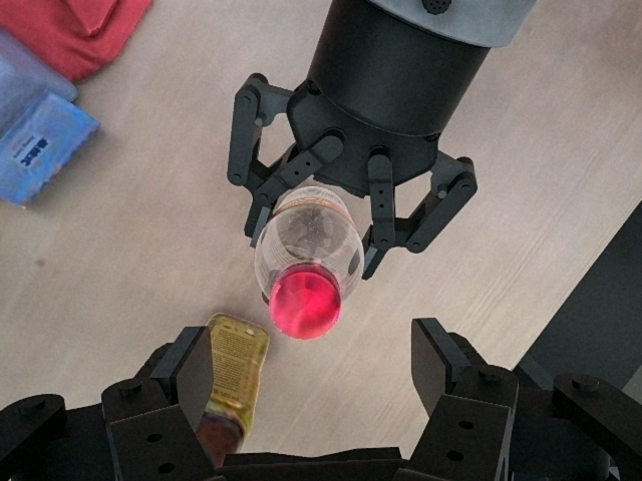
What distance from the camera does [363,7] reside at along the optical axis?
0.19 m

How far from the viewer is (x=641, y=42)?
41.6 centimetres

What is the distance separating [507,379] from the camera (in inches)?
4.18

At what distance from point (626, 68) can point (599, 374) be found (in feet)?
2.90

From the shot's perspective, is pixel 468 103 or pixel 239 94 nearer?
pixel 239 94

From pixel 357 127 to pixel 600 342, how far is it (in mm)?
1061

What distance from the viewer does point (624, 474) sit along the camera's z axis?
0.273 feet

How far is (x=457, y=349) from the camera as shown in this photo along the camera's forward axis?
0.12 meters

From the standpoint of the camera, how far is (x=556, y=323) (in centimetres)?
106.2

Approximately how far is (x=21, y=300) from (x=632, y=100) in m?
0.58

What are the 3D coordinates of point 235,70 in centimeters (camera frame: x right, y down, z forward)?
(-7.3, -14.5, 41.1)

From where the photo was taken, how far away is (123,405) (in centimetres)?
10.0

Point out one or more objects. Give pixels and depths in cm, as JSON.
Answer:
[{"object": "clear bottle", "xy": [328, 221], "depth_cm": 25.2}]

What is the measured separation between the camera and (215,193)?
0.43 metres

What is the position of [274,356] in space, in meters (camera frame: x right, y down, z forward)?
(-0.044, 0.110, 0.460)

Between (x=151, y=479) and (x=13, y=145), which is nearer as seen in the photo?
(x=151, y=479)

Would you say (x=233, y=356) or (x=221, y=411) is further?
(x=233, y=356)

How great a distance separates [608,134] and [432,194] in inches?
9.87
